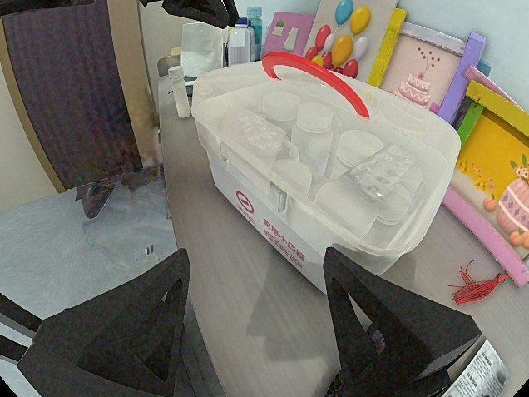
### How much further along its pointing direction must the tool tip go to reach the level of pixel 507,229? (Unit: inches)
1.2 in

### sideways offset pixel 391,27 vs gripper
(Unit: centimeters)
Right: 20.8 cm

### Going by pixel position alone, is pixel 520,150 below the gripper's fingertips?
Nope

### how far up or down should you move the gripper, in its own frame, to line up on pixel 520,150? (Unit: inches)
Up: 1.7 in

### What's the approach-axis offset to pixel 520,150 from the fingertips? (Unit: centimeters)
5.0 cm

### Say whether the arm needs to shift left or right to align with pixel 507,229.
Right

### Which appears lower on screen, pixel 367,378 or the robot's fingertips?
Pixel 367,378

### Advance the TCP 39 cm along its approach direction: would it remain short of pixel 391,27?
Nope

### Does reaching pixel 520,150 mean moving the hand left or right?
Right

